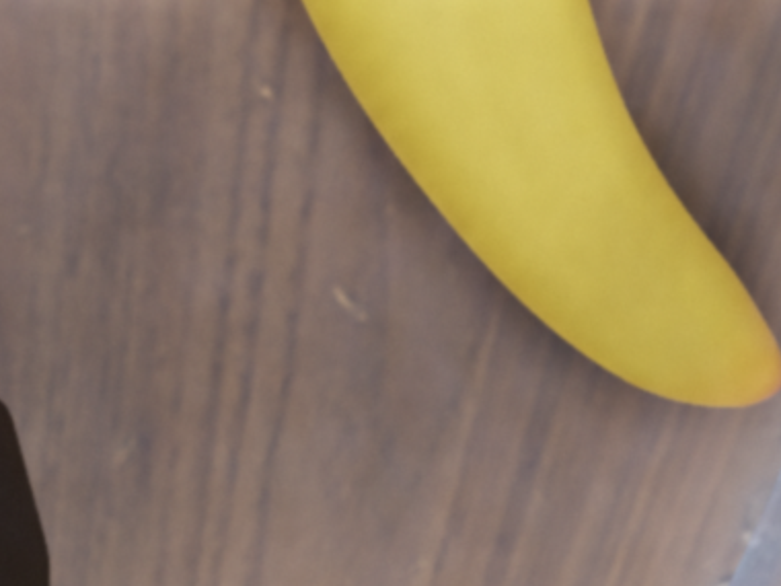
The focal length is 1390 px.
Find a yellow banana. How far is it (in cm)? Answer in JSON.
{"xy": [599, 266], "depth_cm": 20.7}
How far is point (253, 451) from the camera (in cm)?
25.9
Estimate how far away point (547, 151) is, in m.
0.190
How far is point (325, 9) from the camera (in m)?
0.180
